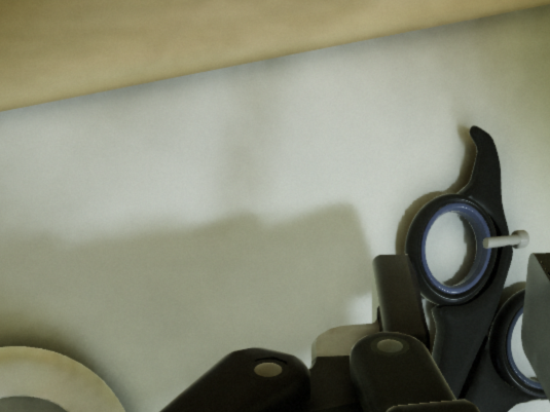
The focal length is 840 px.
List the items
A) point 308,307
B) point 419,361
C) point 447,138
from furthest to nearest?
point 447,138 > point 308,307 > point 419,361

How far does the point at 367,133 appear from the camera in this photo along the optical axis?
0.715 feet

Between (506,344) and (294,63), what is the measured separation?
90mm

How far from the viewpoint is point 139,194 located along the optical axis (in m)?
0.197

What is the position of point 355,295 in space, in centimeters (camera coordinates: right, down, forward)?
(2.0, 2.2, 20.9)

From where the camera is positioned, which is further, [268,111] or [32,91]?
[268,111]

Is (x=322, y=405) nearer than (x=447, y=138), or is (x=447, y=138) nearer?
(x=322, y=405)

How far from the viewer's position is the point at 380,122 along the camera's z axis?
220 mm

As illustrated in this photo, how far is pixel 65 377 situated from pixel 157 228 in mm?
41

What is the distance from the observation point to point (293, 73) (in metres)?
0.214

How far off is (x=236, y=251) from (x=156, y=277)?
20 millimetres

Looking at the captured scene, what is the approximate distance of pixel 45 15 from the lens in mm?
145

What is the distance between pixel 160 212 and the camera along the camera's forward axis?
198 millimetres

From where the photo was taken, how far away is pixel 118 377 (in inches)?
7.40

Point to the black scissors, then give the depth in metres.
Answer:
(468, 346), 0.209 metres

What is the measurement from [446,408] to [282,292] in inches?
4.12

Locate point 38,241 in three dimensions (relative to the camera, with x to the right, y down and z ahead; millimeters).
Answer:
(-52, 8, 188)

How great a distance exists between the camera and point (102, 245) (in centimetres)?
19.2
